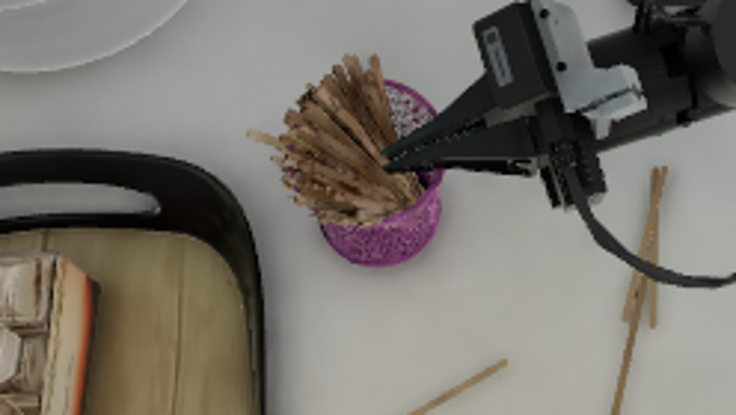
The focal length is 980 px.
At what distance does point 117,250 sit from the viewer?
2.111 ft

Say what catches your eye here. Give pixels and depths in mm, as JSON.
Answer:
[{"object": "purple mesh cup", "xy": [372, 256], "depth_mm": 611}]

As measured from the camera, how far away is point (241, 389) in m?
0.606

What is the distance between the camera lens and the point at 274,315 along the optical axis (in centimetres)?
62.6

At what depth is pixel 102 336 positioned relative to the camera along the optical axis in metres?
0.625

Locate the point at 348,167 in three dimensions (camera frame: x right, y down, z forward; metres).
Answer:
(-0.011, -0.024, 0.580)

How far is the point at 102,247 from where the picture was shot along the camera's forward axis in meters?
0.645

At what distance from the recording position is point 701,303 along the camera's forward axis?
604 mm

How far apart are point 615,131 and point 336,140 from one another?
168mm

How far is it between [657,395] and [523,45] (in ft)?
0.930

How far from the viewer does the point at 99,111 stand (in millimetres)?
685

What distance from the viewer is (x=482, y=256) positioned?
627 mm

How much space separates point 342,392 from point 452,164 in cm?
17.5

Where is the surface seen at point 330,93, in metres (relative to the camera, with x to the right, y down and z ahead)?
(-0.020, -0.065, 0.559)

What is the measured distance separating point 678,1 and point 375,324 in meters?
0.308
